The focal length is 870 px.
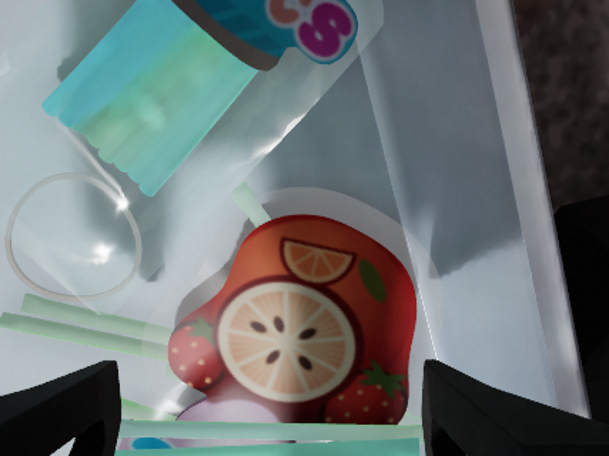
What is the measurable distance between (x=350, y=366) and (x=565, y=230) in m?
0.640

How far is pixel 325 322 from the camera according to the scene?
21.0 cm

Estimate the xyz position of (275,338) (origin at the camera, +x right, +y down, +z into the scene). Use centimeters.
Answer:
(-0.7, 2.7, 21.1)

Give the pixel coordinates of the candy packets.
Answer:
(315, 299)

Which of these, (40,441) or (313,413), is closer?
(40,441)

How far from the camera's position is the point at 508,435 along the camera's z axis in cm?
11.8

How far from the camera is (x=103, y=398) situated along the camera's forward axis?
0.174m

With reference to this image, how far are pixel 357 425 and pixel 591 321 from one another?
1.707 feet

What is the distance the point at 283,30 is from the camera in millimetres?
186

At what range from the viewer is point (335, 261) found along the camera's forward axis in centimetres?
20.6

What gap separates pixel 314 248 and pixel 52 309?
66mm

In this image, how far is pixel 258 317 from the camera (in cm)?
21.0

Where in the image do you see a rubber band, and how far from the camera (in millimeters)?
(36, 287), 212 millimeters

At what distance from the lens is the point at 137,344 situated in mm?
216

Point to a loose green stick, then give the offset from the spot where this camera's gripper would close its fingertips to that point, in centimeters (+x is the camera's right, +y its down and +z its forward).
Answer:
(124, 324), offset (-3.7, -1.1, 2.4)

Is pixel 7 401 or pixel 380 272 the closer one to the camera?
pixel 7 401

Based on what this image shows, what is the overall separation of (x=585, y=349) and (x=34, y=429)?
1.968ft

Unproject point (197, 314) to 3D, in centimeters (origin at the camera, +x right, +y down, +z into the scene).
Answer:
(-2.6, 2.1, 21.0)

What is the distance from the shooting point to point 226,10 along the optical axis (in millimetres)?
185
